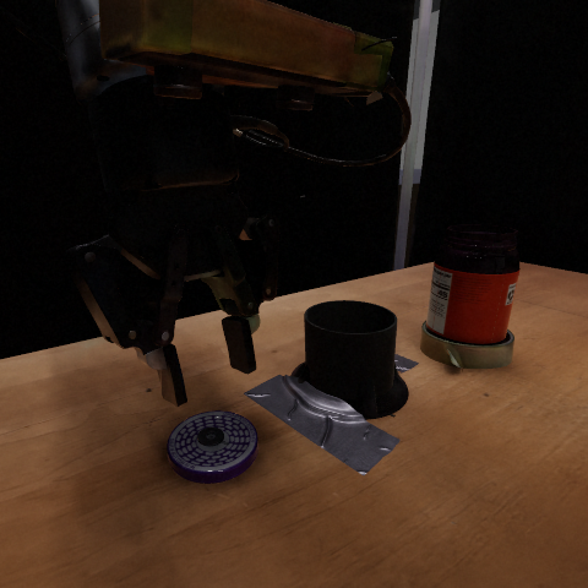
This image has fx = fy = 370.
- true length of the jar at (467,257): 12 centimeters
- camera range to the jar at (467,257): 34 centimeters
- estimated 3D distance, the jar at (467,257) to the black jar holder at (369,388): 16 centimeters
